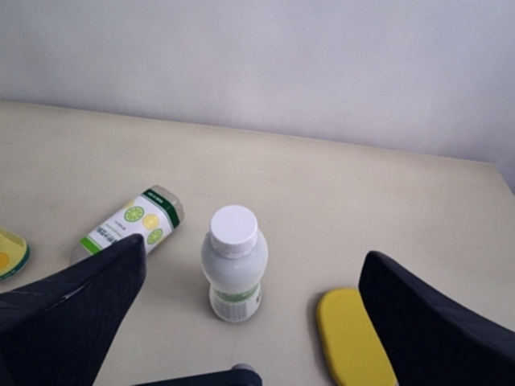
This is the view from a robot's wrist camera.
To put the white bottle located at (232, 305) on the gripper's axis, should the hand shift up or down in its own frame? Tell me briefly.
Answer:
Go down.
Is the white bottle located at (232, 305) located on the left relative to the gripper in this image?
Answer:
yes
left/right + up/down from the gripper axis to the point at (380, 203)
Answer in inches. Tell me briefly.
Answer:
Move 8.5 inches to the right and 4.6 inches down.
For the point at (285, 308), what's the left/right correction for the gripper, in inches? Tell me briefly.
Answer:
Around 1.4 inches to the right.
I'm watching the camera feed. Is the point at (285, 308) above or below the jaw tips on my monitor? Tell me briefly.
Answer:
In the picture, the point at (285, 308) is below the jaw tips.
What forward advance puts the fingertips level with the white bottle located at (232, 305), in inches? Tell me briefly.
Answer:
4.6 inches.
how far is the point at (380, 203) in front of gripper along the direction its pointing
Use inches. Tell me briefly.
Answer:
It's 12.6 inches.
